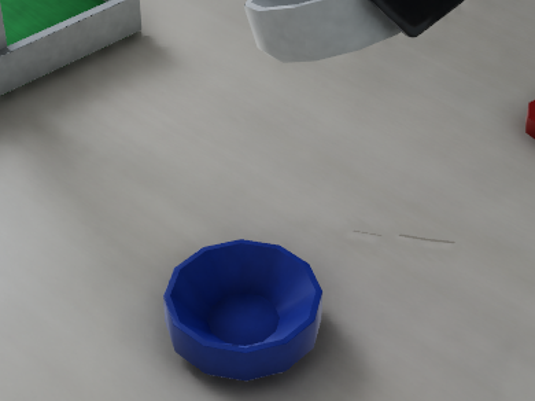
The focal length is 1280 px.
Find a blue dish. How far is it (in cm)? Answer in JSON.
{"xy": [275, 305], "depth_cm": 49.6}
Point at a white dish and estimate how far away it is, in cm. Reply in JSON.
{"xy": [310, 17], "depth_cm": 39.2}
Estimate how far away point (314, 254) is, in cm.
52.6
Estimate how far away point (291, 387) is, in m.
0.473
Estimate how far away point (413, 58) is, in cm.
62.9
